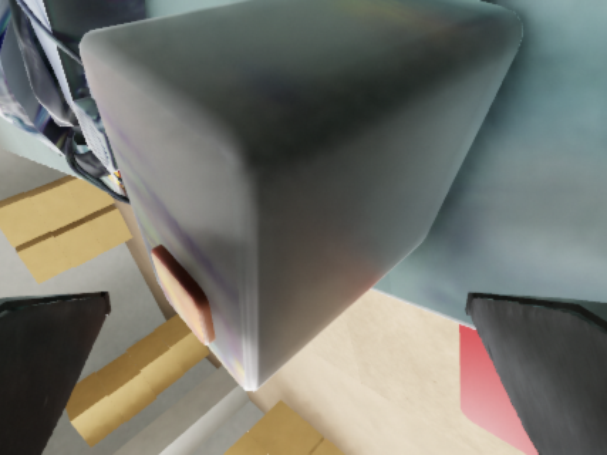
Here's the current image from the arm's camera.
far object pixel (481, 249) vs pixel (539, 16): Pixel (481, 249)
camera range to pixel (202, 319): 90 mm
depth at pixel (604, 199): 103 mm
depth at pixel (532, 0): 93 mm
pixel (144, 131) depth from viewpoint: 64 mm
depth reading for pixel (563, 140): 102 mm
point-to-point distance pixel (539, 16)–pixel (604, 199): 51 mm
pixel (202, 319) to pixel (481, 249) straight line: 103 mm
